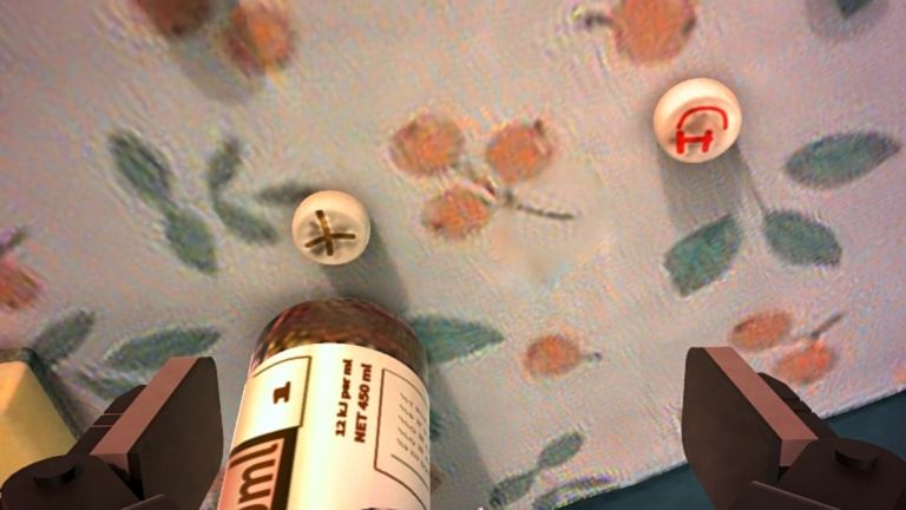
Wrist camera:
**Question:** How far are the gripper fingertips from the spot at (x=90, y=243) (centimeters)?
**Answer:** 16.2 cm

**Question:** Where is the spot at (x=123, y=193) vertically relative to where my hand is pointing, in the wrist camera image (centimeters)?
**Answer:** Up by 1.8 cm

**Question:** How far forward is the spot at (x=123, y=193), measured from the fingertips along where the gripper points (centimeters)?
**Answer:** 10.5 cm

**Question:** left/right + up/down from the gripper's centerline to the spot at (x=585, y=509)
Give it in centimeters.
**Answer:** Right by 6.6 cm and down by 15.0 cm

**Question:** How far is the spot at (x=585, y=509) beyond where the jaws currently end, along the gripper axis (centimeters)?
**Answer:** 18.7 cm

